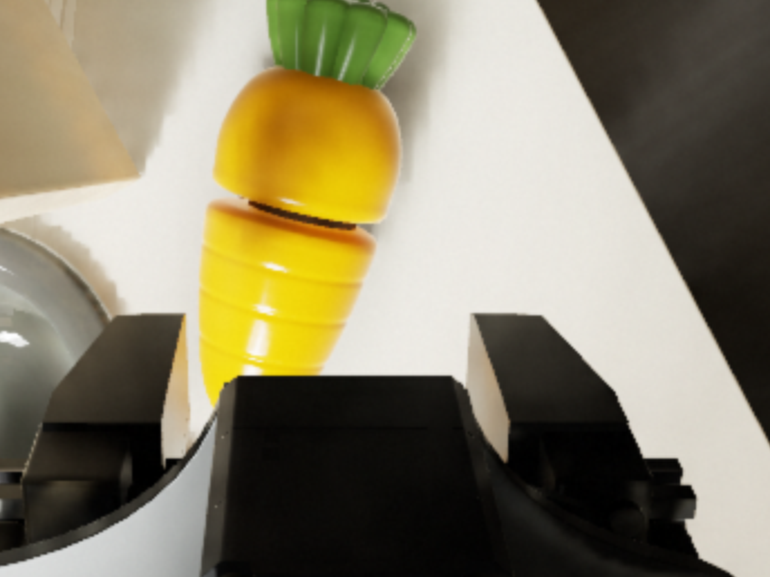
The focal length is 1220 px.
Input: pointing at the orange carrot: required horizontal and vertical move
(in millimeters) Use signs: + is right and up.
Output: -4, +7
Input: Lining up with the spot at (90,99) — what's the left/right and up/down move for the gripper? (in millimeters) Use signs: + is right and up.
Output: -48, +30
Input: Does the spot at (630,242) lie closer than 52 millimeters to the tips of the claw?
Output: No
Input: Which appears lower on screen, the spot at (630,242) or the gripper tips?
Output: The gripper tips
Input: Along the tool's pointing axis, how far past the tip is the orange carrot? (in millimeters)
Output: 27
